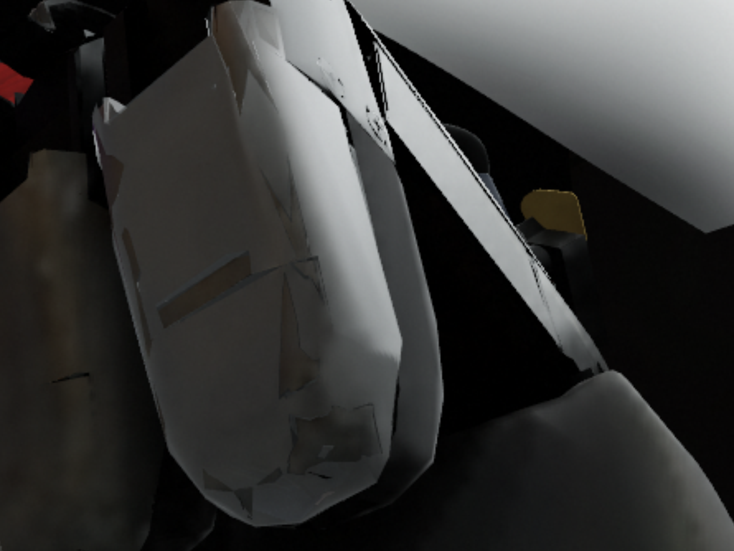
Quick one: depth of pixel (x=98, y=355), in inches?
about 2.1 in
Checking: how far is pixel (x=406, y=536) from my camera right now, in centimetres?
about 7.2 cm
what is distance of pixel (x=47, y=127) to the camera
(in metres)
about 0.074 m
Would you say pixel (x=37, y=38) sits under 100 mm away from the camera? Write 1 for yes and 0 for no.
1
